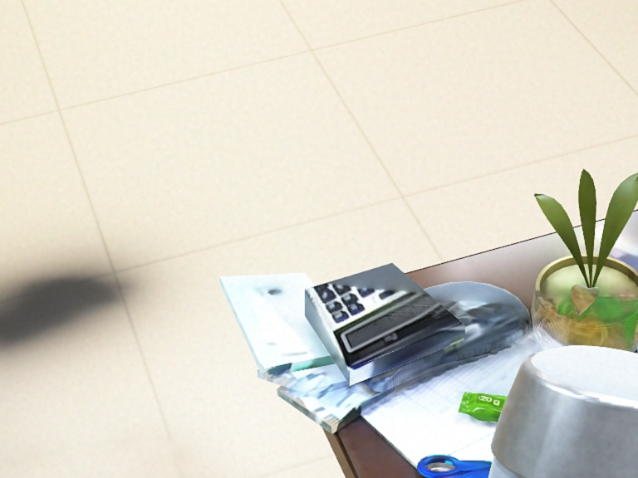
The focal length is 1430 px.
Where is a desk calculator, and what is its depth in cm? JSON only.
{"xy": [384, 304], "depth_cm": 144.2}
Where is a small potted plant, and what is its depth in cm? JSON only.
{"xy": [563, 292], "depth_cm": 146.1}
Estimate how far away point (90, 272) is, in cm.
278.4
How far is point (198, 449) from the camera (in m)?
2.41
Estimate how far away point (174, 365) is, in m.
2.57
